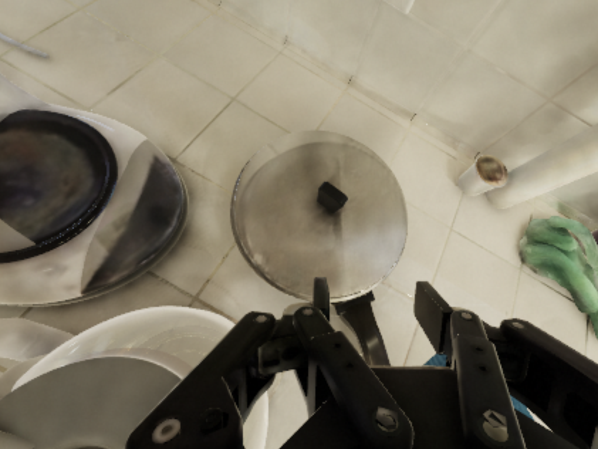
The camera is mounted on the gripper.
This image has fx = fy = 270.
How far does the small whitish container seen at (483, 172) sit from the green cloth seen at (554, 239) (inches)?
5.3 inches
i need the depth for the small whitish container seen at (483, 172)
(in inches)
12.3 inches
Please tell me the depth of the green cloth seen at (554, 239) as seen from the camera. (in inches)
12.4 inches
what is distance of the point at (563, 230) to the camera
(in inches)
13.1 inches
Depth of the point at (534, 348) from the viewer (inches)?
3.5 inches
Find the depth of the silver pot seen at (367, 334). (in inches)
9.2 inches
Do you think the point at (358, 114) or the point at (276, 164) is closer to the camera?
the point at (276, 164)
